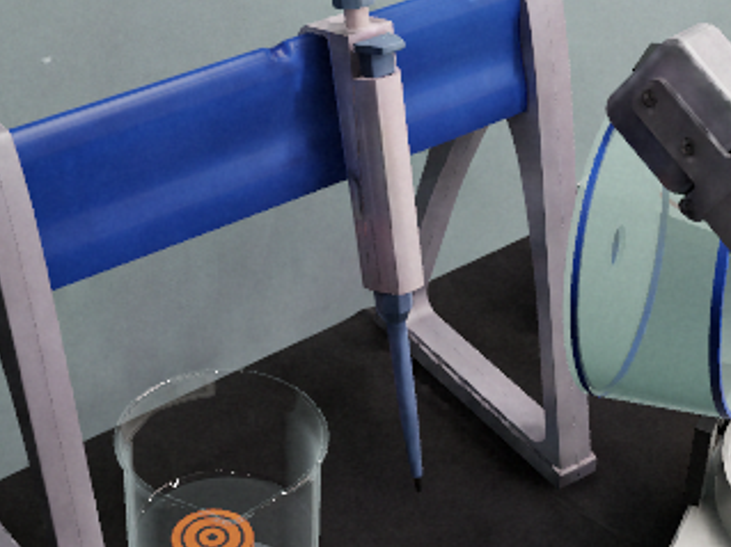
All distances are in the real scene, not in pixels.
> The point at [470, 410] to the point at [83, 170], how far?
approx. 1.1 ft
> How far does the camera sit from the point at [315, 129]?
approx. 2.7 ft
> Along the viewing direction, how far away is the point at [257, 239]?
approx. 4.8 ft
> So how far away from us is the point at [661, 5] in this picture?
approx. 5.4 ft
> what's the real distance the point at [661, 5] to the point at [262, 321]
approx. 1.5 ft
> Could you check if the point at [292, 17] is closer to the camera than 10 ft? (yes/no)
yes
> The point at [83, 170] nearer to the lens than the point at [470, 410]? (yes/no)
yes
